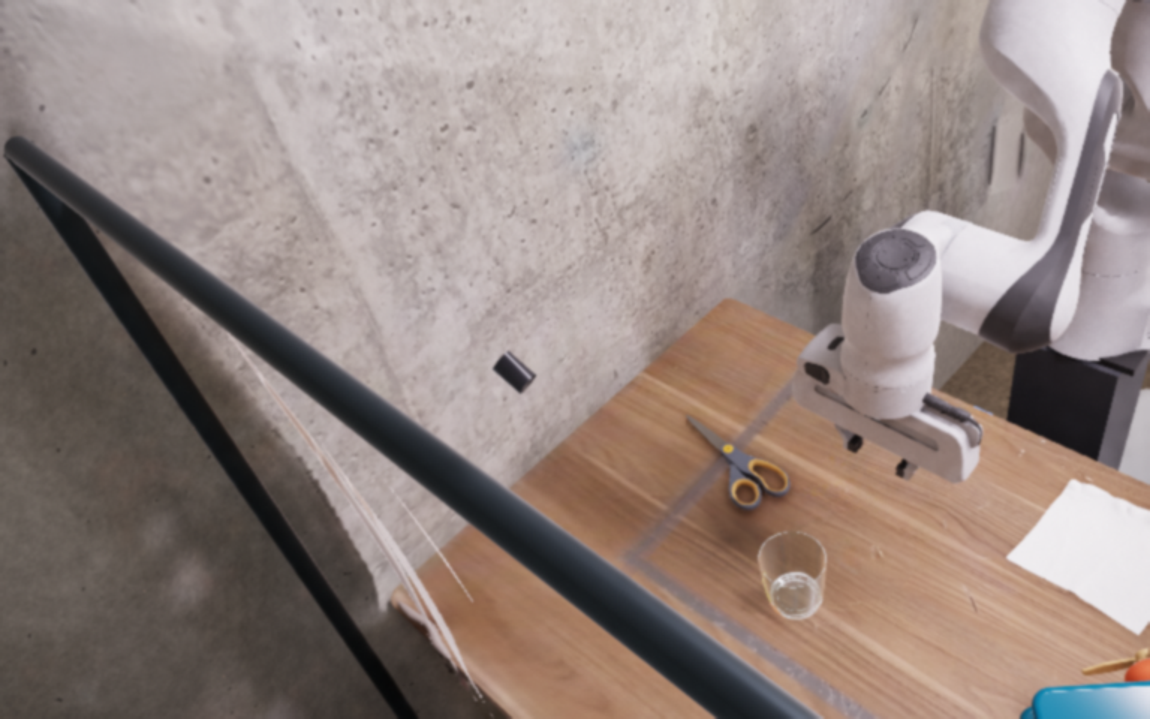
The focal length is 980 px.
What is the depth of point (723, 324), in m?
1.580
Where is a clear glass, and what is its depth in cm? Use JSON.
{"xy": [788, 551], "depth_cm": 119.4}
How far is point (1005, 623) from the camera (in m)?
1.130
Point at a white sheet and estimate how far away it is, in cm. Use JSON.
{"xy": [1086, 537], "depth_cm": 118.5}
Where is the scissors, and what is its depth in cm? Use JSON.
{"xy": [741, 468], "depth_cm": 135.2}
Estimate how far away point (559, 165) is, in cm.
123.5
